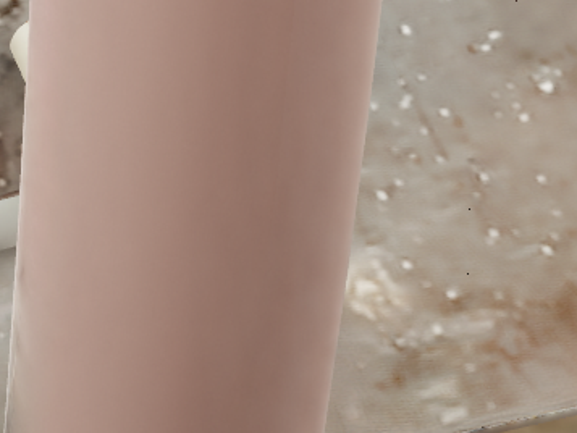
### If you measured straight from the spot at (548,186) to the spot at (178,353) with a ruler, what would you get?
around 0.9 feet

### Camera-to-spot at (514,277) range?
around 5.6 feet

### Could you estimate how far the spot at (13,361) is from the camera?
around 5.1 feet

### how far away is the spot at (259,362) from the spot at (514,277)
around 0.8 feet

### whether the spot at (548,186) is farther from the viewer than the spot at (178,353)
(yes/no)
yes

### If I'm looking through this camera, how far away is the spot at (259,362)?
around 4.9 feet

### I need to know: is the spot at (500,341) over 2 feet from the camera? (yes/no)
yes

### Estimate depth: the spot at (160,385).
around 4.9 feet

